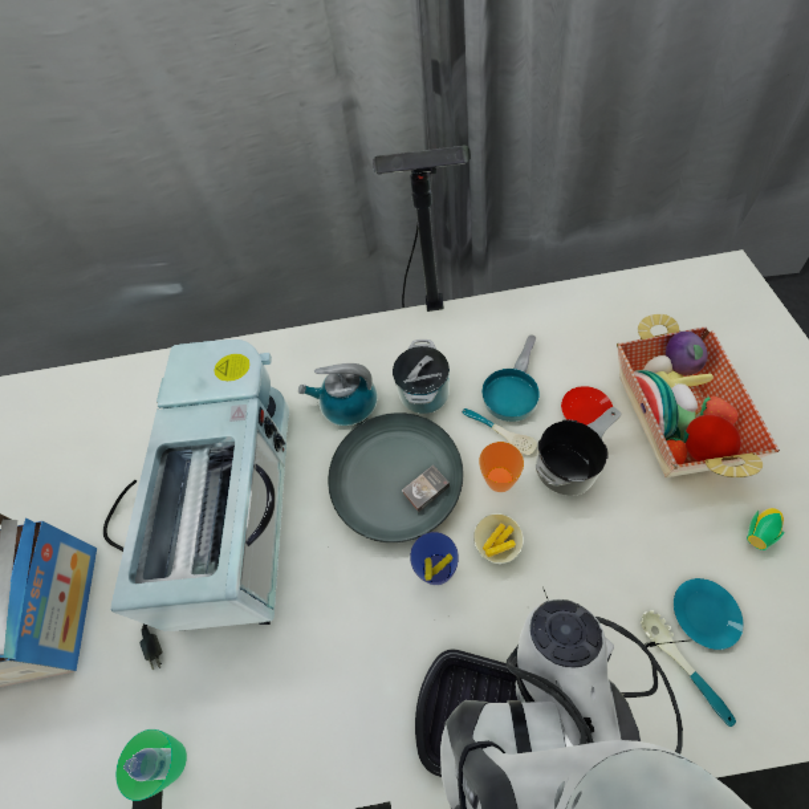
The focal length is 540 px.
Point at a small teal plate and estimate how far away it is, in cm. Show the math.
Pixel: (702, 620)
Endpoints: (687, 635), (729, 592)
Span in the image = sqrt((729 - 687)^2 + (635 - 592)^2) = 60 px
Physical span ≈ 9.9 cm
Depth = focal length * physical span / span in the image = 540 * 9.9 / 60 = 89.1 cm
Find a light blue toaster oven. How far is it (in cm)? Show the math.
Pixel: (207, 394)
Endpoints: (191, 629), (213, 341)
Span in the image = sqrt((213 - 191)^2 + (629 - 341)^2) = 289 px
Physical span ≈ 47.3 cm
Depth = focal length * physical span / span in the image = 540 * 47.3 / 289 = 88.4 cm
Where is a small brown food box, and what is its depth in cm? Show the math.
Pixel: (433, 488)
Endpoints: (409, 501), (442, 474)
Span in the image = sqrt((442 - 409)^2 + (501 - 474)^2) = 43 px
Physical span ≈ 7.6 cm
Depth = focal length * physical span / span in the image = 540 * 7.6 / 43 = 95.4 cm
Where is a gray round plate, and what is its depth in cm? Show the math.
Pixel: (383, 464)
Endpoints: (327, 477), (462, 477)
Span in the image = 462 - 327 = 135 px
Physical span ≈ 25.1 cm
Depth = focal length * physical span / span in the image = 540 * 25.1 / 135 = 100.4 cm
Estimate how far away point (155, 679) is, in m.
0.877
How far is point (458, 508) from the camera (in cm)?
99.1
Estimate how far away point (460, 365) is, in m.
1.174
